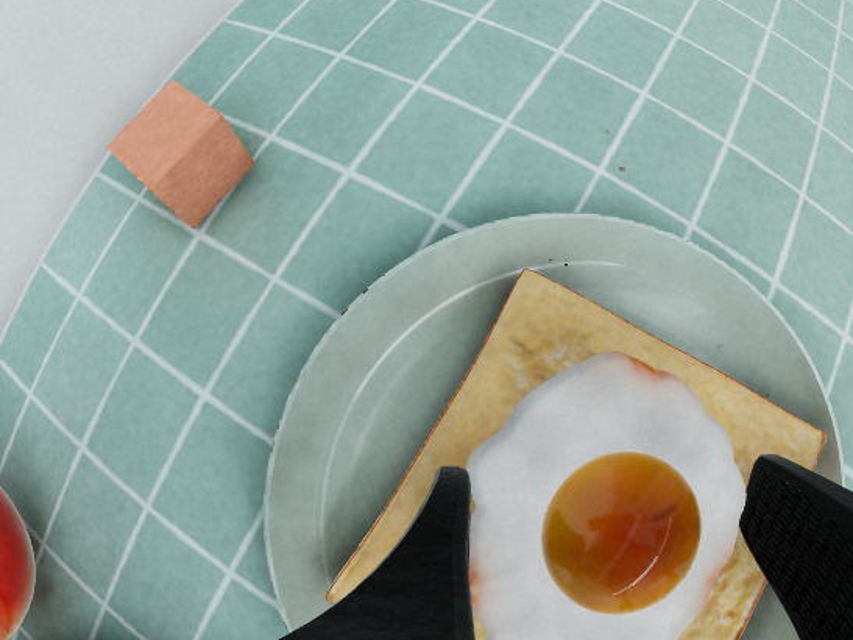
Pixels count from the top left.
what correction lines the end effector up with the orange-red cube? horizontal and vertical
Measure in centimeters. Round it. Write numbers in words.
=> left by twelve centimetres, up by nine centimetres
Along the approach axis only, how far from the fingertips to the orange-red cube? Measure in centimeters. Round it. Write numbers in words.
=> seven centimetres
